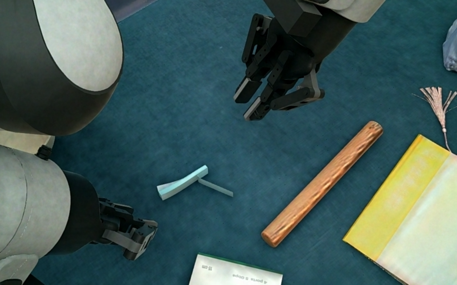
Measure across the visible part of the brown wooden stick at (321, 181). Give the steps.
Actual size: about 2.5 cm
Edge pixels: (315, 176), (329, 189)
Apparent size = sqrt((329 - 315)^2 + (189 - 176)^2) = 19 px
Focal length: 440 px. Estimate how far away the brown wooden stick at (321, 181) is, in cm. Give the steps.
Distance from the camera = focal length * actual size / apparent size = 440 * 2.5 / 19 = 57.9 cm
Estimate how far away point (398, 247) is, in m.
0.581
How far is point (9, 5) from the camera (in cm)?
21.1
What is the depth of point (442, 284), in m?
0.550
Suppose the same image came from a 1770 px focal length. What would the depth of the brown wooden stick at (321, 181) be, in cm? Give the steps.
Distance from the camera = focal length * actual size / apparent size = 1770 * 2.5 / 19 = 232.9 cm
